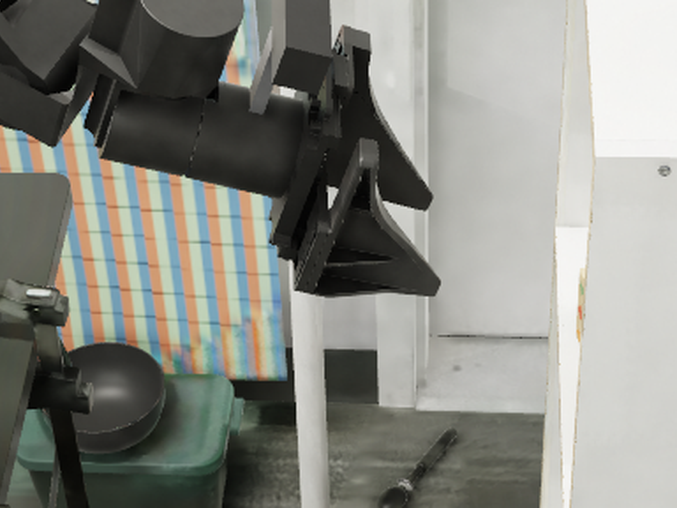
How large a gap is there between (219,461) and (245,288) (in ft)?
0.711

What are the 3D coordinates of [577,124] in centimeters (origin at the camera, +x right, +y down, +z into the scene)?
(15.1, -8.2, 126.0)

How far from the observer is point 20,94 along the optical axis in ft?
3.496

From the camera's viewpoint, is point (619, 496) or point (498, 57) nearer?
point (619, 496)

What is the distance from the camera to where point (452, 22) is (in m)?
2.448

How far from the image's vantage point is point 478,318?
9.114 feet

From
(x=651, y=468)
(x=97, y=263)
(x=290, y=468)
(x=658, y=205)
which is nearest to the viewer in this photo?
(x=658, y=205)

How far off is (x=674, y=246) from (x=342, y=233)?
0.745ft

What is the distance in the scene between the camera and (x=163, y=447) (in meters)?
2.473

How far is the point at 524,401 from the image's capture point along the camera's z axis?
2709 mm

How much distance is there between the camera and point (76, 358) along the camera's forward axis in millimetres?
2517

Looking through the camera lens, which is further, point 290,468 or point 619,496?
point 290,468

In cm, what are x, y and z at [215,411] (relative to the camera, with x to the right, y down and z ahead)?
(-15.5, 20.0, 251.6)

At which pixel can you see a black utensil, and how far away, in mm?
(390, 500), 2566 mm

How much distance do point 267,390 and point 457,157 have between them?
1.383 feet

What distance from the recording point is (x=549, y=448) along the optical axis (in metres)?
1.460

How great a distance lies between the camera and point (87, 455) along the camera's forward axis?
2.466 m

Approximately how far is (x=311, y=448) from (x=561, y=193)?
40.31 inches
